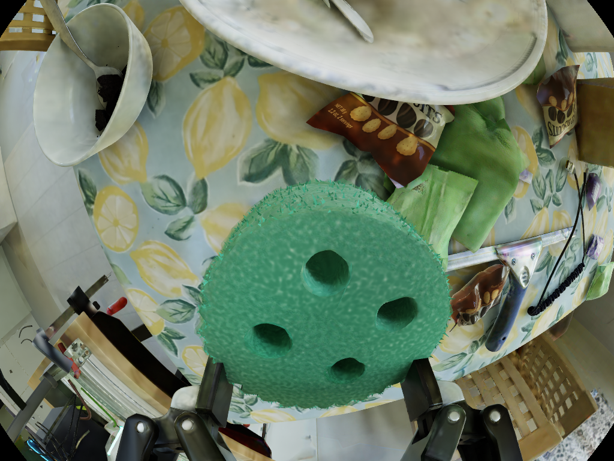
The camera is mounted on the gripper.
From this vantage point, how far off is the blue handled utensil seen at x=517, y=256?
Its depth is about 8.7 in.

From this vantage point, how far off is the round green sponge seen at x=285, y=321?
Its depth is about 3.1 in.

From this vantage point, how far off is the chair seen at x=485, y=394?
Its depth is about 18.8 in.

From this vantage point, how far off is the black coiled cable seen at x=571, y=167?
Its depth is about 7.3 in.

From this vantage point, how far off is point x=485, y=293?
Its depth is about 8.5 in.

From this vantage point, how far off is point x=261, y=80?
Its depth is about 7.2 in.

